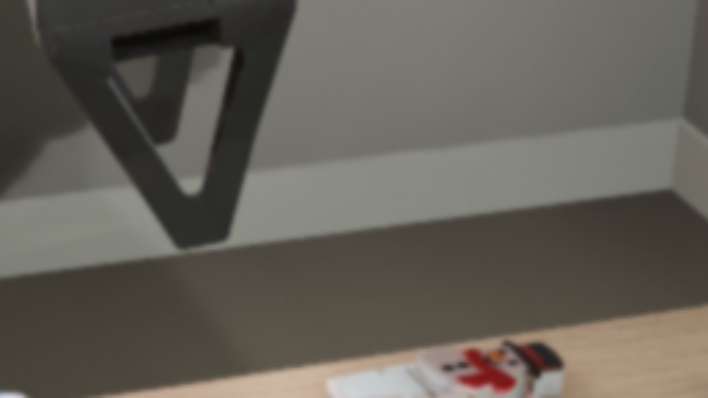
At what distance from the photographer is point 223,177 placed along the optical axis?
679 mm

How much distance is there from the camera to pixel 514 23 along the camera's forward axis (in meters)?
2.676

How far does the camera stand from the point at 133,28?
25.32 inches

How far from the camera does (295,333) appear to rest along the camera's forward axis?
2.474 meters

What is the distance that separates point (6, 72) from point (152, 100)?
172.3 cm

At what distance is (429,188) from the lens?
8.878 ft

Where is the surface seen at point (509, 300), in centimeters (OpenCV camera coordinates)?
(15.7, 10.3, 256.5)

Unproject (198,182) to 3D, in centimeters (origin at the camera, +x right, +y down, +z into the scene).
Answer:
(-15.9, -1.7, 259.0)

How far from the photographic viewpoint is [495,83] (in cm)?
269.8

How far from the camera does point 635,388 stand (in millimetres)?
889

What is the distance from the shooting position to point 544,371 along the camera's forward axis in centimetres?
87.3

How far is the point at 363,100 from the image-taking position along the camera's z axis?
264.2 cm

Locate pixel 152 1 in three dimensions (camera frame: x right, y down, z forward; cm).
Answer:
(-5.1, -5.0, 64.2)
